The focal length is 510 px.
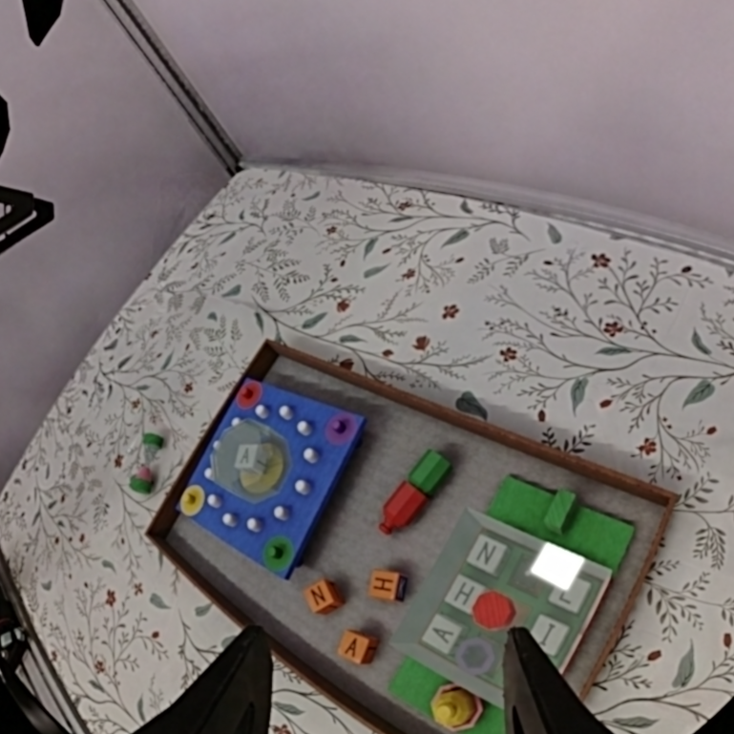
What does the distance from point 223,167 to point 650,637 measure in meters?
0.896

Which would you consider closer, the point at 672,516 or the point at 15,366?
the point at 672,516

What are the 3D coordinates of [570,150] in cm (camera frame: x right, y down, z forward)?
(18.8, -20.5, 41.9)

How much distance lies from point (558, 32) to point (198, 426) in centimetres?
50.4

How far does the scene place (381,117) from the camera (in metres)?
0.541

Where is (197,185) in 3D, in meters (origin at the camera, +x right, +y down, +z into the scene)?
(-0.298, -0.312, 0.809)

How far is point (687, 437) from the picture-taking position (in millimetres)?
312

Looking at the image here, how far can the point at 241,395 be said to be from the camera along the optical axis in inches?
18.27

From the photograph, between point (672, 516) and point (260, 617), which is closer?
point (672, 516)

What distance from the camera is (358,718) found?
0.917 feet

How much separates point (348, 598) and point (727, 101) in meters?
0.471

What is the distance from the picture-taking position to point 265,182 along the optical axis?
2.396 feet

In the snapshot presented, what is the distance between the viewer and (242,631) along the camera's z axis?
0.317 ft

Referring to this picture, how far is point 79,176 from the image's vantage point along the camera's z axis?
25.56 inches

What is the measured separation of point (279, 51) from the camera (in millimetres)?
524

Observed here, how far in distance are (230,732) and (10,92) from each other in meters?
0.791

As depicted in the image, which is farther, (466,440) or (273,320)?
(273,320)
